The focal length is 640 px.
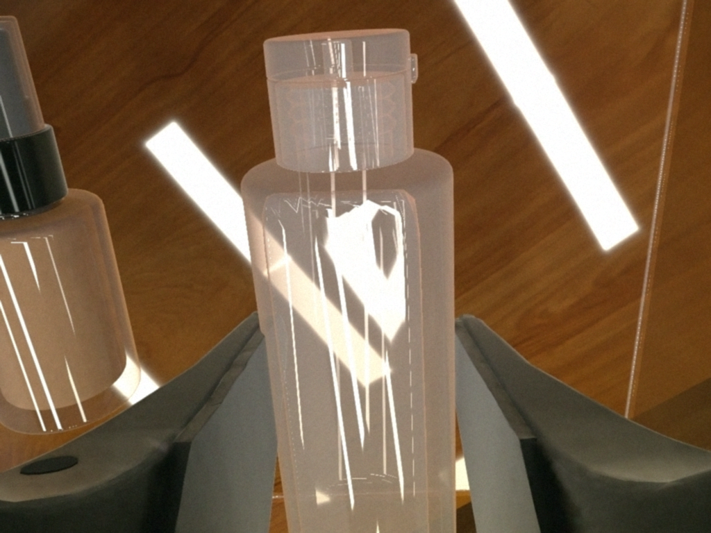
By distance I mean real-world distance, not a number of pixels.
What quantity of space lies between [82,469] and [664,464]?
0.060 metres

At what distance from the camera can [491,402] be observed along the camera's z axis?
9.7 cm

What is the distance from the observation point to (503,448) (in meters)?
0.090

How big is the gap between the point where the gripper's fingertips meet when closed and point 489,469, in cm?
5.0

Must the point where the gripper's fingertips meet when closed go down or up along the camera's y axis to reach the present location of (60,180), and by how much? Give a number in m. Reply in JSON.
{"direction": "up", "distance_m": 0.030}

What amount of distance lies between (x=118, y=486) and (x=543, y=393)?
0.059 meters

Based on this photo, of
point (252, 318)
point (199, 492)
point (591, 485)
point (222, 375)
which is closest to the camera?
point (591, 485)

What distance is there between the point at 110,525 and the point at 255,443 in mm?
54

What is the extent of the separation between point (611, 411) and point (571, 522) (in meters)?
0.021

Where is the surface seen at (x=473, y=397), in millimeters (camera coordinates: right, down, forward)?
(21, 23, 114)

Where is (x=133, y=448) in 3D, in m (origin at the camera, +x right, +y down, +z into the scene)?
(-0.026, 0.022, 0.077)

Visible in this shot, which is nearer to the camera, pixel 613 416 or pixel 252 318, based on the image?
pixel 613 416

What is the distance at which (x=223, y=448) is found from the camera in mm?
95

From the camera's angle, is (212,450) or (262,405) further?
(262,405)

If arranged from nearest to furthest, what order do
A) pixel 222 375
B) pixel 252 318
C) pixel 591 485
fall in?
pixel 591 485
pixel 222 375
pixel 252 318

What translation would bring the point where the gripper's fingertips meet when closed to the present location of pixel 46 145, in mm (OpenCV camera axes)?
(-70, -37, 2)

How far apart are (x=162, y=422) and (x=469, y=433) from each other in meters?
0.062

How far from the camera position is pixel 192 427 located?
8.5 centimetres

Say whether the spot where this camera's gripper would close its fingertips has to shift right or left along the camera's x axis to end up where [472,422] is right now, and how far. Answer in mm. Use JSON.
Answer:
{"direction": "right", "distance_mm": 21}

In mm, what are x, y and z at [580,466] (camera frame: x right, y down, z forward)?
(23, 20, 65)

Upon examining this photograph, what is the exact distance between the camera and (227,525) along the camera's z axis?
0.317ft

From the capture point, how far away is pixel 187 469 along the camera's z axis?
0.079 meters

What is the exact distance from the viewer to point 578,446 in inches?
2.85

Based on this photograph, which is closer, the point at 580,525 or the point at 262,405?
the point at 580,525

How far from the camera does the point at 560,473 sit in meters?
0.070

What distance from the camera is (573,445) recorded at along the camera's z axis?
0.240 ft
